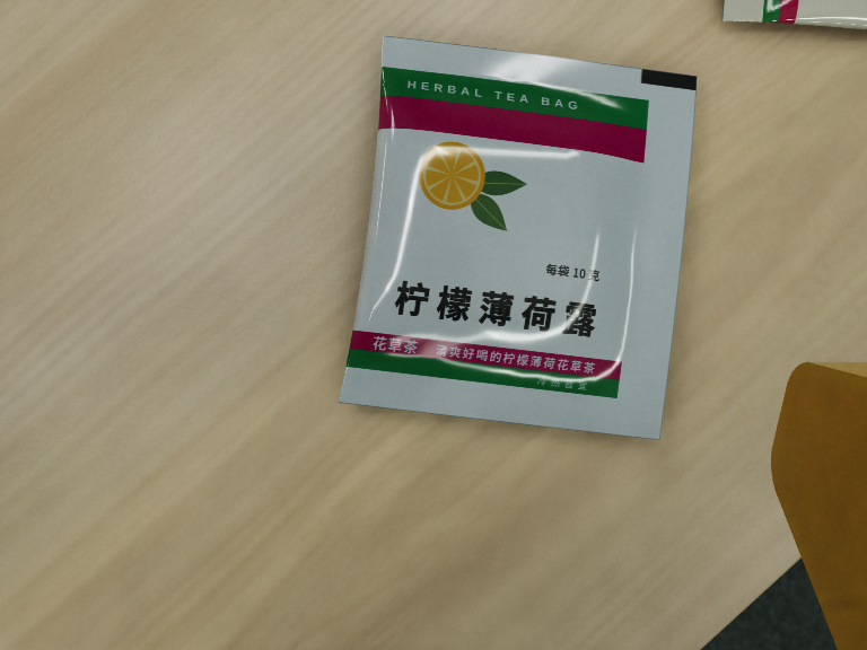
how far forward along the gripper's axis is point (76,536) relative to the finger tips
About 0.061 m.
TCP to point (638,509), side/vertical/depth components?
You'd move 0.057 m to the right, 0.068 m down and 0.065 m forward.
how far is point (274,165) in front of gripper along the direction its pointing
Approximately 0.100 m.
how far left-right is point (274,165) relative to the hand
Should be 0.023 m to the left.
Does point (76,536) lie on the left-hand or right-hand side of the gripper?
Going by the photo, left.
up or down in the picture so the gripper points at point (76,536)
Should be down.
